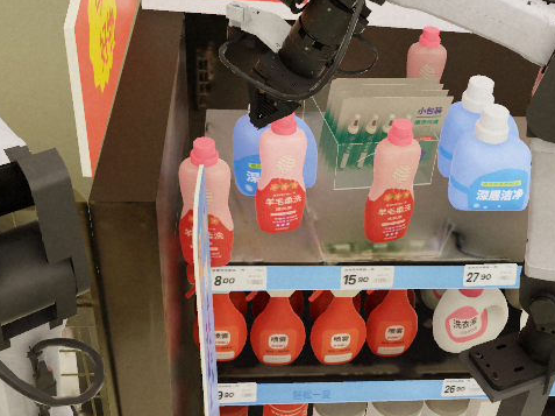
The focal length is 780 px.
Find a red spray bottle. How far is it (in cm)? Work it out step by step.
Pixel: (339, 337)
Edge pixels: (310, 332), (366, 332)
Size in pixels = 366 - 310 = 56 px
Physical size ~ 9.5 cm
Distance from the camera = focal length * physical size / size in pixels = 780 * 9.5 / 56 = 132.3 cm
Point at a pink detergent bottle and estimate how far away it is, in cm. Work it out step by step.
Pixel: (290, 191)
Edge pixels: (259, 179), (303, 180)
Size in pixels = sqrt((303 - 259)**2 + (180 - 179)**2) = 44 px
Physical size ~ 6.5 cm
Distance from the camera = focal length * physical size / size in pixels = 780 * 6.5 / 44 = 115.2 cm
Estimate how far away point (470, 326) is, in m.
1.33
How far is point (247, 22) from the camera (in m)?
0.91
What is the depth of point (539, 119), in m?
0.81
